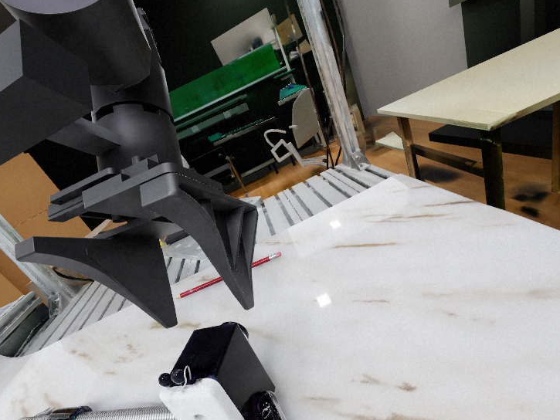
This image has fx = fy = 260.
**How far is the point at 304,220 from me, looking through this camera?**
It's 49.0 cm away.

**Is the point at 511,376 more remote from the camera than the point at 7,391?**
No.

**depth from camera for the point at 269,245**
It's about 46.1 cm away.

